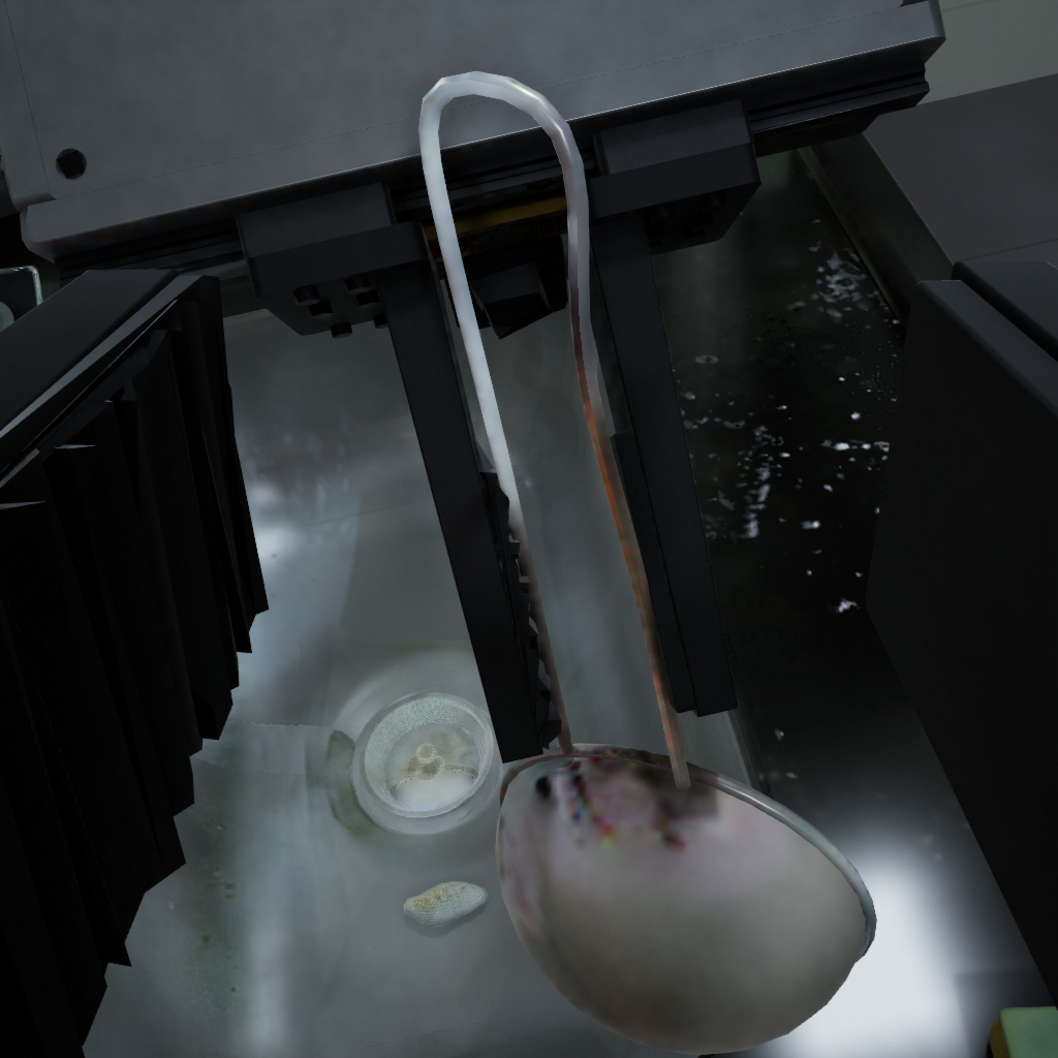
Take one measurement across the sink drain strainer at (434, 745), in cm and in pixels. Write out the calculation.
Real size ≈ 7.2 cm
Opposite edges: (378, 802), (475, 705)
Size in the image = √((475 - 378)² + (802 - 705)²) = 137 px
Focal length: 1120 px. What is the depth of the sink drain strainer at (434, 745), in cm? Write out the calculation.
Depth = focal length · real size / size in the image = 1120 · 7.2 / 137 = 58.9 cm
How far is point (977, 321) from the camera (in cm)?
6.9
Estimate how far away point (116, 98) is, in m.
0.17
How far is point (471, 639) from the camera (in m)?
0.17
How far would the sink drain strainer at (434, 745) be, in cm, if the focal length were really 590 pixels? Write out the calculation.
Depth = focal length · real size / size in the image = 590 · 7.2 / 137 = 31.0 cm
